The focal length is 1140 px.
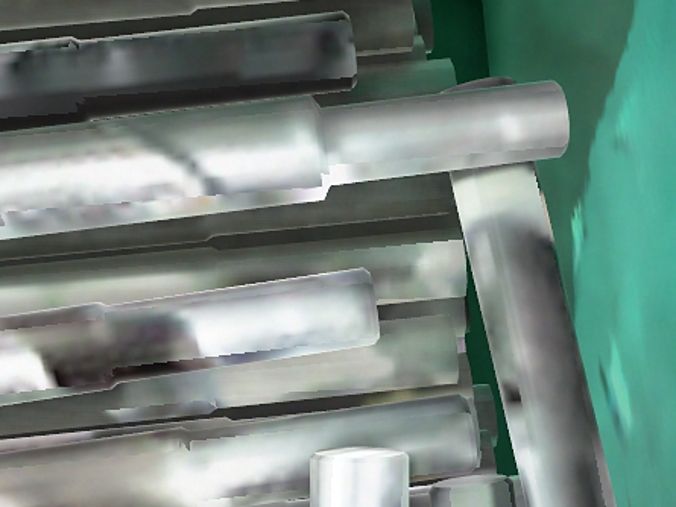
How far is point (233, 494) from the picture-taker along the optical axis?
0.13 m

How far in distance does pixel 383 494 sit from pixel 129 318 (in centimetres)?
3.9

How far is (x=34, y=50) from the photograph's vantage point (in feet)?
0.45

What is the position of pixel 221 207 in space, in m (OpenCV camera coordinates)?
(-0.013, -0.005, 0.132)

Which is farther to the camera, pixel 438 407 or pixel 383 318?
pixel 383 318

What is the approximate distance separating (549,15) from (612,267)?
0.04 metres

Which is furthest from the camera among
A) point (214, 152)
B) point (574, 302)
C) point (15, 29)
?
point (574, 302)

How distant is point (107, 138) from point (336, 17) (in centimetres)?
3.2

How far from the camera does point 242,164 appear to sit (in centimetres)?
12.8

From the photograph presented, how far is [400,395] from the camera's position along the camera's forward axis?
159 mm

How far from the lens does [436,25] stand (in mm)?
220

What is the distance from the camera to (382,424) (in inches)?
5.23

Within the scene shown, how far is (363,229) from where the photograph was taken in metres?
0.16

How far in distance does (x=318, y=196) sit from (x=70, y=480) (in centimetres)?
4.3

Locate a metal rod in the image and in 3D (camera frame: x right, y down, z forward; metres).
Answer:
[530, 281], at (0.023, 0.003, 0.139)

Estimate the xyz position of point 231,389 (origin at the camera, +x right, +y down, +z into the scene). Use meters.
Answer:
(-0.014, 0.018, 0.149)

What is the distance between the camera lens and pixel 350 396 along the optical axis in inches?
6.25

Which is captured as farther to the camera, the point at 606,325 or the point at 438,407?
the point at 606,325
